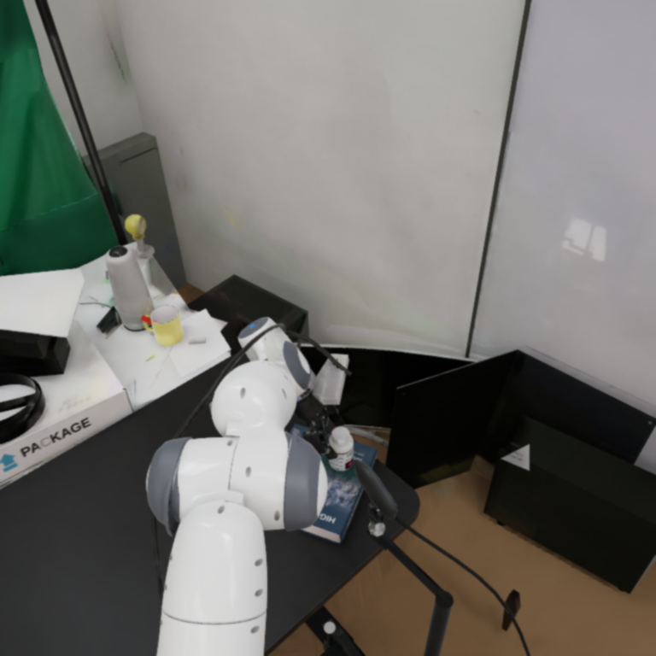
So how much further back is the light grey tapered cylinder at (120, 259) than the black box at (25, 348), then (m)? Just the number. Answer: 0.23
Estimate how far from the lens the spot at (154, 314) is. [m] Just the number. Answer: 1.78
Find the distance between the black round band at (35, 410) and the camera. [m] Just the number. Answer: 1.42
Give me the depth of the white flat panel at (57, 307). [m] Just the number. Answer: 1.54
